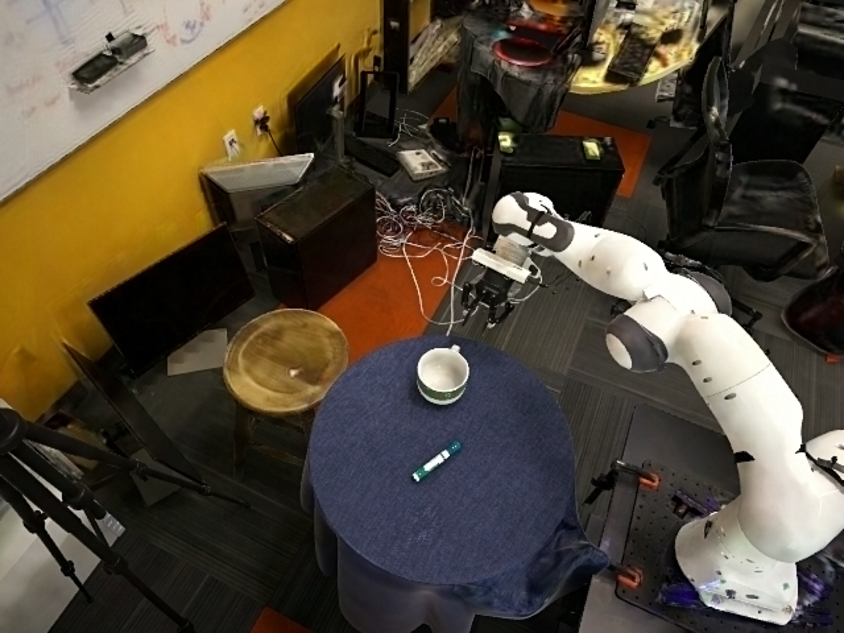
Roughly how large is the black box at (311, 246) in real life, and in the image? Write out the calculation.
True size ≈ 52.5 cm
Endpoints: (267, 276), (375, 205)
Apparent size = sqrt((375 - 267)^2 + (276 - 205)^2) = 129 px
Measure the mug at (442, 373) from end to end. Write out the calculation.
True size ≈ 13.3 cm
Endpoints: (438, 348), (447, 403)
Apparent size = sqrt((447 - 438)^2 + (403 - 348)^2) = 56 px
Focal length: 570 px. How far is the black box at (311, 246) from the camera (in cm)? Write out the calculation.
Distance = focal length * true size / apparent size = 570 * 52.5 / 129 = 232.0 cm
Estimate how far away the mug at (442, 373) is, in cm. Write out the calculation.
Distance = focal length * true size / apparent size = 570 * 13.3 / 56 = 135.4 cm
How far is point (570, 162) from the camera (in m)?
2.33
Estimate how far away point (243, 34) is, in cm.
221.9
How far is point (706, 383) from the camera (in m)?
0.87
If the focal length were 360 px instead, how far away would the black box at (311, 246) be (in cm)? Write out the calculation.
Distance = focal length * true size / apparent size = 360 * 52.5 / 129 = 146.5 cm
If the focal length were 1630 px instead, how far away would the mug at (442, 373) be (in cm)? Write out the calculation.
Distance = focal length * true size / apparent size = 1630 * 13.3 / 56 = 387.1 cm
